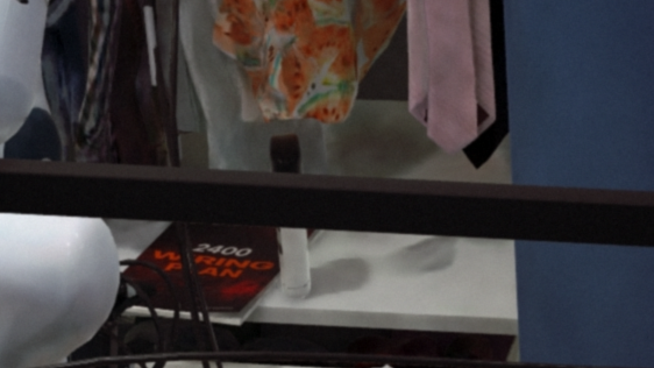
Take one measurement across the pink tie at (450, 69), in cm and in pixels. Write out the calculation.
Actual size: about 7.2 cm
Endpoints: (408, 71), (492, 69)
Apparent size = sqrt((492 - 408)^2 + (71 - 69)^2) = 84 px
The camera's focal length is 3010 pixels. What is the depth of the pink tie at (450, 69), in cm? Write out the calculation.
Distance from the camera = focal length * actual size / apparent size = 3010 * 7.2 / 84 = 258.0 cm
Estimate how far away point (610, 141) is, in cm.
233.3
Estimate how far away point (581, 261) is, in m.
2.383
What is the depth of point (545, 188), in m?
1.468
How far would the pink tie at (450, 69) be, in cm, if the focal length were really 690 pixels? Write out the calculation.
Distance from the camera = focal length * actual size / apparent size = 690 * 7.2 / 84 = 59.1 cm
